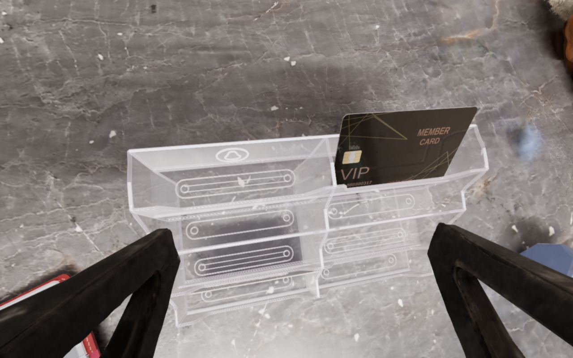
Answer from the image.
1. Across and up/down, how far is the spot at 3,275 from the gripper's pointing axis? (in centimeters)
Move the gripper 21.0 cm left and 8.6 cm down.
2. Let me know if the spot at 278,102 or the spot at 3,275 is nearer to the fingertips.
closer: the spot at 278,102
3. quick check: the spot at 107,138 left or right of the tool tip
I'd say left.
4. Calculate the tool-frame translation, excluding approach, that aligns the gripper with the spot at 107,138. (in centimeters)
Shift 15.4 cm left and 1.2 cm down.
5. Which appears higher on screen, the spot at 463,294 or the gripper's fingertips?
In the image, the gripper's fingertips appear higher than the spot at 463,294.
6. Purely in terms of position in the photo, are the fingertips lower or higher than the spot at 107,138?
In the photo, the fingertips appear lower than the spot at 107,138.
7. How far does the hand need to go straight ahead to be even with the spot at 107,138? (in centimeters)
13.2 cm forward.
